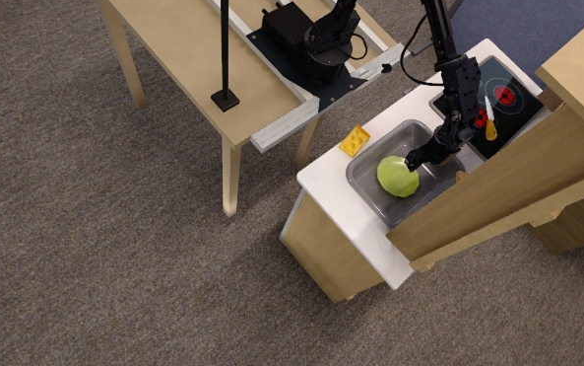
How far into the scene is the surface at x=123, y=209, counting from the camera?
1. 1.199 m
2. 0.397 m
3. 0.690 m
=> 1
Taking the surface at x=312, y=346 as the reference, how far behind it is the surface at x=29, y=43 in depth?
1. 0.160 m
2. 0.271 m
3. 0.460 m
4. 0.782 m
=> 2
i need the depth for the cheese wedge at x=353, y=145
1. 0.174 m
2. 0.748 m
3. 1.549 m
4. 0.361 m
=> 2
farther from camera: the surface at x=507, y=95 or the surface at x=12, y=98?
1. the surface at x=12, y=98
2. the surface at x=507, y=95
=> 1
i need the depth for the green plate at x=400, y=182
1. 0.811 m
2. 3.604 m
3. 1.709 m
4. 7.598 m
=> 1
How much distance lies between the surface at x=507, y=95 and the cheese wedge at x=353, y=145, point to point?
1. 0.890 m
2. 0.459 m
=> 2
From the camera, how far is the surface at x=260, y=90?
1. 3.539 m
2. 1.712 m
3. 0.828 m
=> 3
